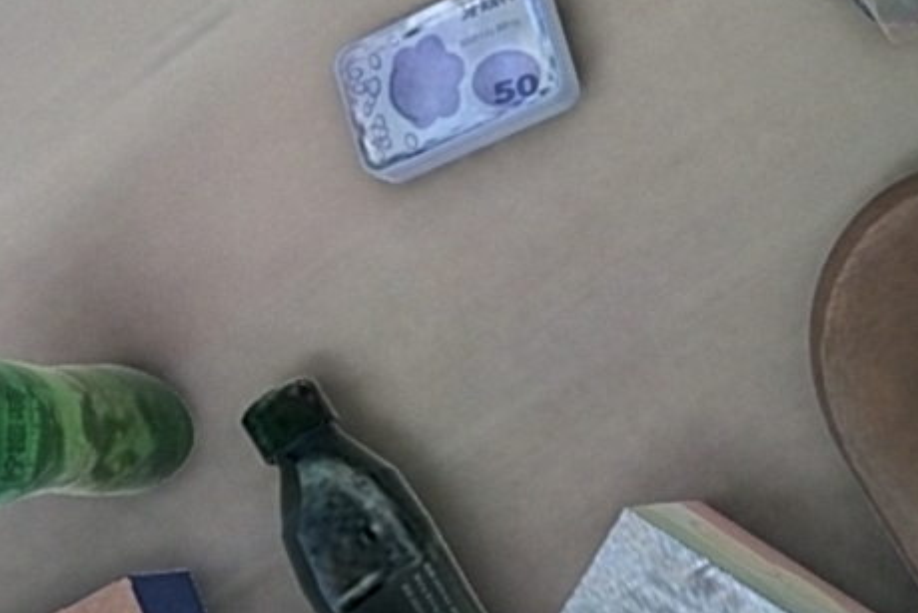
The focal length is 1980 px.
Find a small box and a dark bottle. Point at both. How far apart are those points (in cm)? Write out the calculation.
Small box: at (469, 58), depth ≈ 70.2 cm
Dark bottle: at (384, 582), depth ≈ 67.3 cm
Difference in the image plane ≈ 18.6 cm
Depth difference = 70.2 − 67.3 = 2.9 cm
Total distance = √(difference in the image plane² + depth difference²) = √(18.6² + 2.9²) = 18.8 cm
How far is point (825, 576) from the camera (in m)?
0.68
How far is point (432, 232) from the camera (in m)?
0.73
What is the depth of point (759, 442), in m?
0.69
